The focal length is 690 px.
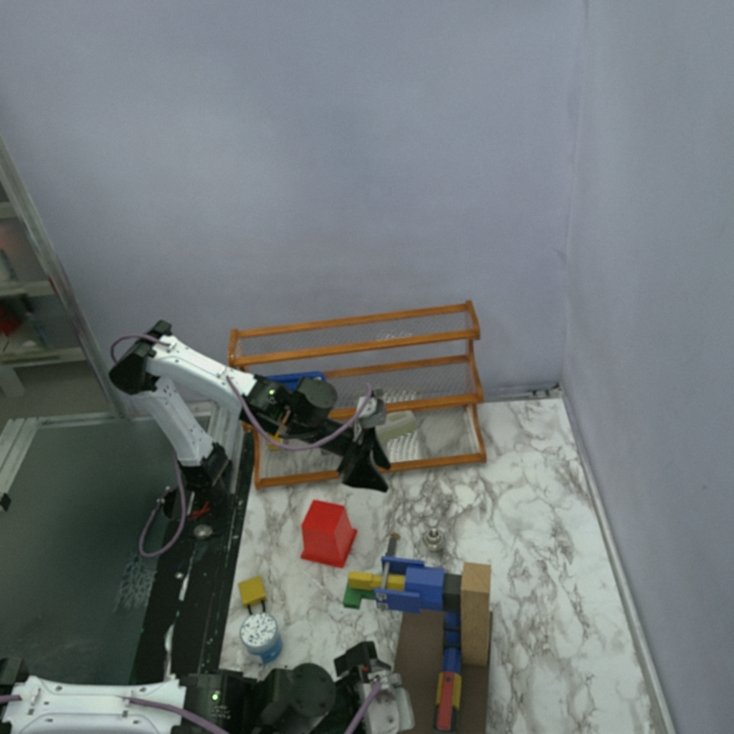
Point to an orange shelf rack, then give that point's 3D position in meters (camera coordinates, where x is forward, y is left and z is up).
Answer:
(441, 378), at (1.452, -0.157, -0.023)

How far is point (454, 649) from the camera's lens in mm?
1118

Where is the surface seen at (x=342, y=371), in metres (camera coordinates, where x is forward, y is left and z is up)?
(1.493, 0.052, -0.010)

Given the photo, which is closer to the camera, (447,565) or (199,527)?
(447,565)

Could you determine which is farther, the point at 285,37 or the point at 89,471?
the point at 89,471

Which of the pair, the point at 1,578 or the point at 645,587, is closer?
the point at 645,587

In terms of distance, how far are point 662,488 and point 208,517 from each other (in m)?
0.873

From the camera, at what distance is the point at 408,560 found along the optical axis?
1.054m

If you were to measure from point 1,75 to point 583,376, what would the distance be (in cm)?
120.9

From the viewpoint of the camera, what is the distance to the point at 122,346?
1.557m

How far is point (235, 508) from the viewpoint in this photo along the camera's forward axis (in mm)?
1448

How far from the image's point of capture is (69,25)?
111.2 centimetres

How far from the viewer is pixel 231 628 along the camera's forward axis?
4.079ft

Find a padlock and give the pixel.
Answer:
(253, 588)

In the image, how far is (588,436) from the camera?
1426mm

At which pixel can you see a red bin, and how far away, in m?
(334, 545), 1.283 m

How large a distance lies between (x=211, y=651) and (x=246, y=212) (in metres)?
0.806

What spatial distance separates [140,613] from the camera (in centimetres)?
128.3

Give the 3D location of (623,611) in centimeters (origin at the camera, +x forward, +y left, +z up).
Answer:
(120.8, -44.9, -42.7)

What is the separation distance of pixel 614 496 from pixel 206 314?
90.4 cm
